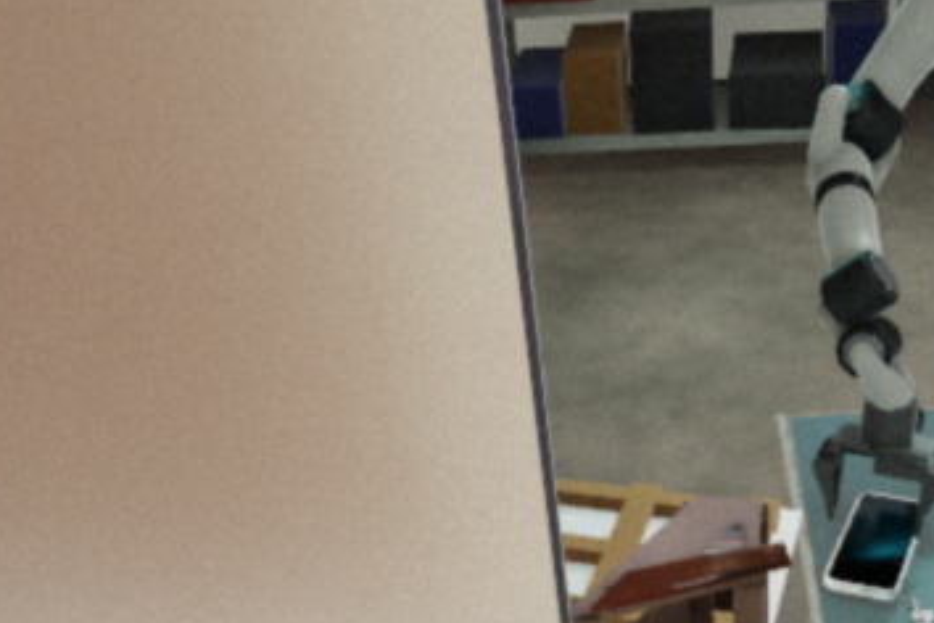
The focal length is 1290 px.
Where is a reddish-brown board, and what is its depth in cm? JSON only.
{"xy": [671, 579], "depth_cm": 140.8}
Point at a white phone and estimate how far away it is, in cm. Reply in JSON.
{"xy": [856, 558], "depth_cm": 137.0}
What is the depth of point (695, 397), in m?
2.988
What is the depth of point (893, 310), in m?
3.221
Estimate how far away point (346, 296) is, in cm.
91.5
